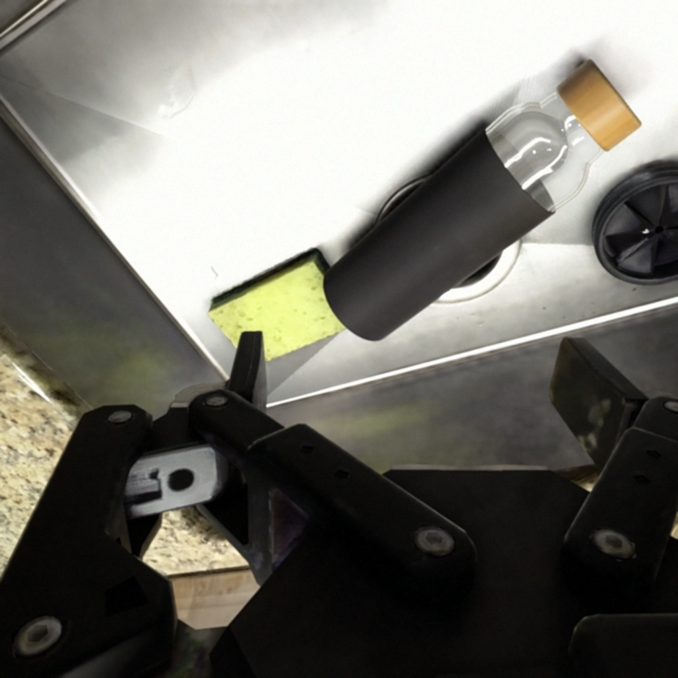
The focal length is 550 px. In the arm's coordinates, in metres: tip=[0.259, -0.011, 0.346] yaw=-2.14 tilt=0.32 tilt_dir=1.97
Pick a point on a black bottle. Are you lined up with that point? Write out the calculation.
Black bottle: at (532, 140)
Where the gripper would land: (429, 99)
Offset right in the image ≈ 0.060 m
Offset up in the image ≈ 0.001 m
Image right, in the arm's axes = (cos(yaw), sin(yaw)) = (cos(-2.14), sin(-2.14)) = (-0.539, -0.842)
Image up, in the arm's axes = (-sin(yaw), cos(yaw)) = (0.842, -0.539)
Move = offset right × image right + offset up × image up = 0.060 × (-0.539, -0.842) + 0.001 × (0.842, -0.539) = (-0.031, -0.051) m
New position = tip + move = (0.259, -0.011) + (-0.031, -0.051) = (0.228, -0.062) m
Length of the move = √((-0.031)² + (-0.051)²) = 0.060 m
Lined up (within 0.02 m)? 0.060 ≥ 0.02, so no
